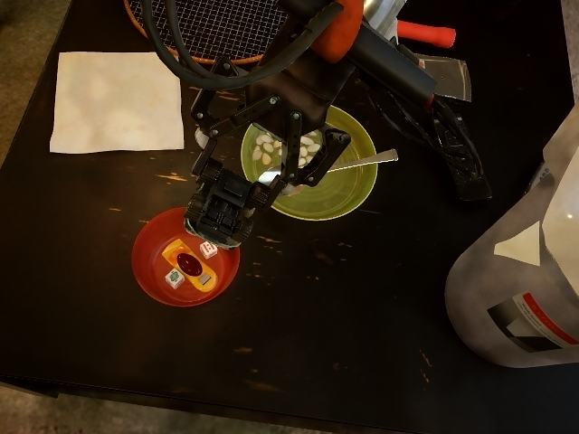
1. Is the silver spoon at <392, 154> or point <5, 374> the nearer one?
point <5, 374>
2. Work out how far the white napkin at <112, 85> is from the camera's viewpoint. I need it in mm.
707
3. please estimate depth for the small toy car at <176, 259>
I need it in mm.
604
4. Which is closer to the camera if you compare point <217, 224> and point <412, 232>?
point <217, 224>
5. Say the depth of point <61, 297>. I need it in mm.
586
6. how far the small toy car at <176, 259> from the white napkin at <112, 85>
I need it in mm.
278
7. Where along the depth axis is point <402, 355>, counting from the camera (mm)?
612
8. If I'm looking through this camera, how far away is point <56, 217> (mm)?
623
